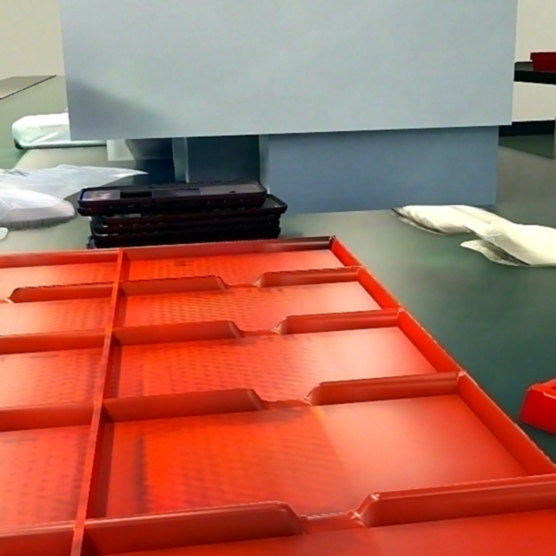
What's the depth of the translucent plastic bag at 45,194 in this frame? around 89.6 centimeters
What is the distance between the camera and the point at 393,197? around 91.4 centimeters
Tell me the distance from the camera to the point at 185,414. around 39.8 centimeters
I'm wondering how far the point at 351,237 is from the translucent plastic bag at 45,194. around 33.6 centimeters
Estimate the true distance between the point at 40,373 and the point at 197,423. around 11.3 centimeters
Using depth, how far is the point at 532,177 from the point at 393,197? around 28.5 centimeters
I'd like the distance from the camera to the point at 351,237. around 78.9 centimeters
I need to know which is nearer the camera, the point at 532,177 or the point at 40,373. the point at 40,373
